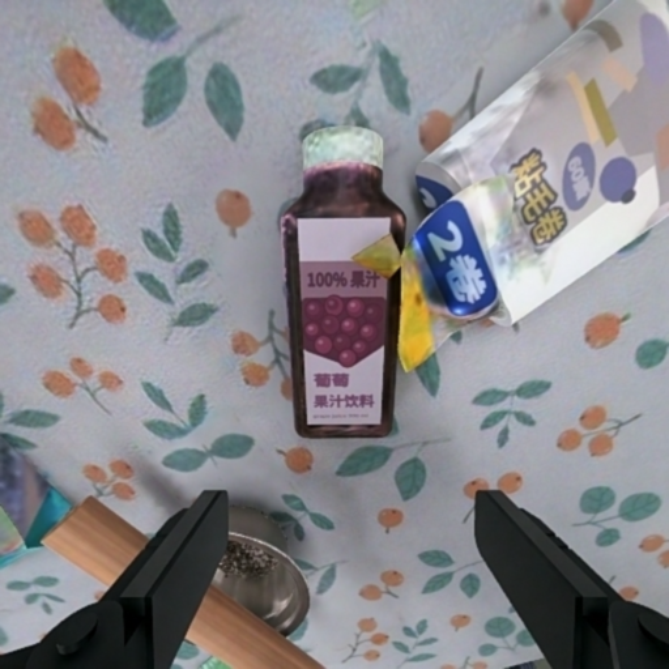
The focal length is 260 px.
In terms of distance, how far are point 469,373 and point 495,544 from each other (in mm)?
125

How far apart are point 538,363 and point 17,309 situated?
0.363 metres

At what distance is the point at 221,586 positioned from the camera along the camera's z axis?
0.236 metres

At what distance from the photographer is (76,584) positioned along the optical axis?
259 millimetres

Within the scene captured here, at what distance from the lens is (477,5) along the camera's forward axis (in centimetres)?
13.0

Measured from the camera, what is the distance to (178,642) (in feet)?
0.202

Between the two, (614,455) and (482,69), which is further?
(614,455)

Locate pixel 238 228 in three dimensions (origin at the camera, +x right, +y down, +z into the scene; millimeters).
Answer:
(-59, -66, 161)

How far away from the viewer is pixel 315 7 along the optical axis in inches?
5.13

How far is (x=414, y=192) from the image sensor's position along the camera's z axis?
15.5 centimetres

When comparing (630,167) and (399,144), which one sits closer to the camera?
(630,167)

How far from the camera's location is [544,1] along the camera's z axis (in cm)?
12.9

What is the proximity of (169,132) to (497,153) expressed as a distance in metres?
0.169

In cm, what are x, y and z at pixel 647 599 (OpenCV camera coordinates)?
(31.3, 26.4, 26.1)

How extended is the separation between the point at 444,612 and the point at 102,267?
43.2cm

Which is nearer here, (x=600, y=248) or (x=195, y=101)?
(x=600, y=248)

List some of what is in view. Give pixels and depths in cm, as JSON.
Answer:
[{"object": "white garbage bag rolls", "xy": [507, 209], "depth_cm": 11.2}, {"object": "dark purple juice bottle", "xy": [339, 397], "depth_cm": 14.9}]

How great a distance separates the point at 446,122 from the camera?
0.473ft
